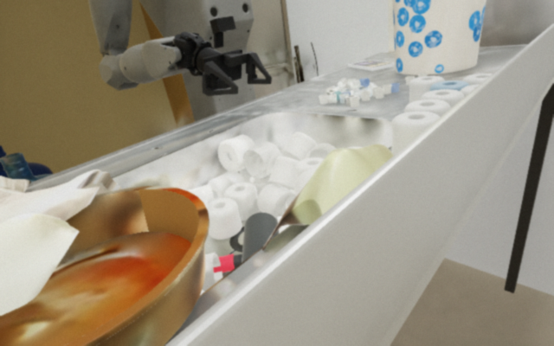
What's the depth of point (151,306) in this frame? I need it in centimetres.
18.1 cm.
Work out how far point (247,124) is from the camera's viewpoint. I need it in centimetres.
67.7 cm.
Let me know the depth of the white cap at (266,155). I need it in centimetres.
56.9 cm.
